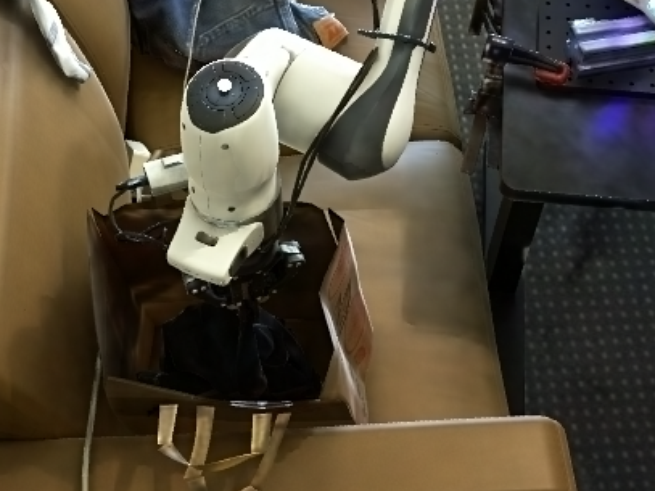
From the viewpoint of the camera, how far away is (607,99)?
1.60 meters

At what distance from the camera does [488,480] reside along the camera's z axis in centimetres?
134.8

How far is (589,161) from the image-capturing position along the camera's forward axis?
1.54 m

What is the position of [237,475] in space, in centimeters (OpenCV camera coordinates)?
(-9.8, 25.1, 134.0)

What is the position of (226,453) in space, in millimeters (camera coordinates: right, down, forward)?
(-111, 228, 1354)

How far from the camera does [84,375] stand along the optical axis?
1.41 metres

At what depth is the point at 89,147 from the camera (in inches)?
61.63

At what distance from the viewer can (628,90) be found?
1.59 meters

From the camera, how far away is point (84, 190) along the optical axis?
4.969 feet

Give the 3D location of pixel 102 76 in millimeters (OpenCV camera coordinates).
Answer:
(-322, -241, 1772)

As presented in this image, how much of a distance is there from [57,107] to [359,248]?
1.607 feet

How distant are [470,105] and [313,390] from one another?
0.45 metres

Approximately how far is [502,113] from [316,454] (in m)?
0.51

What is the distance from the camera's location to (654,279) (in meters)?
2.34

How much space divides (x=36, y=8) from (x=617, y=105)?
2.374 ft

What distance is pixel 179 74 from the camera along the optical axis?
6.498ft

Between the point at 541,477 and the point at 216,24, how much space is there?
90.0 cm

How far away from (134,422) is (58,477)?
0.19 metres
